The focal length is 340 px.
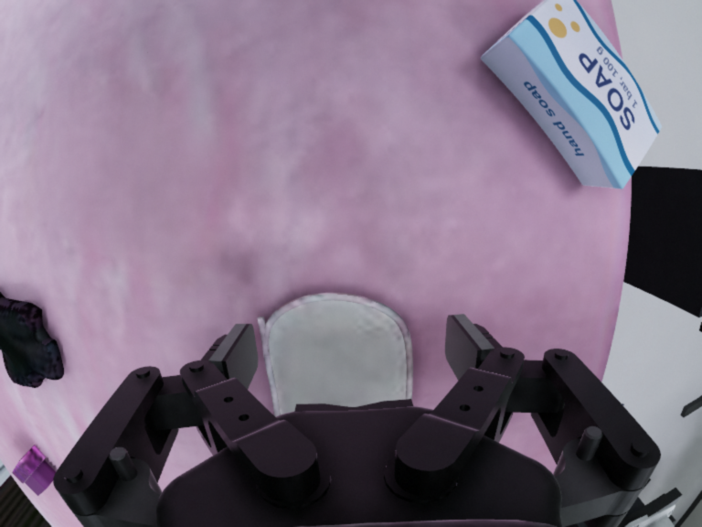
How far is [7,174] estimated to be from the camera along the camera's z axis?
0.493 ft

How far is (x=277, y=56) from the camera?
147 mm

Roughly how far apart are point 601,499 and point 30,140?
12.67 inches

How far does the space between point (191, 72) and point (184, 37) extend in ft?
0.079

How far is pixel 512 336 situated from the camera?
7.41 inches

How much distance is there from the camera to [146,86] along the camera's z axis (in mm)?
146

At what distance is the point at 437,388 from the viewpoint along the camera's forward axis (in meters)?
0.195

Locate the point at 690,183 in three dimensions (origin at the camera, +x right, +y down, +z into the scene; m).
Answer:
(0.333, -0.078, 0.204)

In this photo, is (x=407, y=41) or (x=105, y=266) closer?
(x=407, y=41)

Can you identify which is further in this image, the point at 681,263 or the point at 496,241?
the point at 681,263

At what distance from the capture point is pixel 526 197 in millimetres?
168

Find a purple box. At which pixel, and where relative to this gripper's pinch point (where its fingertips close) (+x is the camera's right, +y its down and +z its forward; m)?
[38, 481], offset (-0.329, 0.197, 0.040)

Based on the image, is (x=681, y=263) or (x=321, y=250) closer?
(x=321, y=250)

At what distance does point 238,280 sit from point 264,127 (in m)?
0.081

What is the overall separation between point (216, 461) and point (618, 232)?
0.243 m

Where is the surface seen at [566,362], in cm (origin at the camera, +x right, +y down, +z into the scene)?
(6.8, 3.1, 8.9)

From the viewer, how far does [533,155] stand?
0.162 meters

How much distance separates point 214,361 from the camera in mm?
106
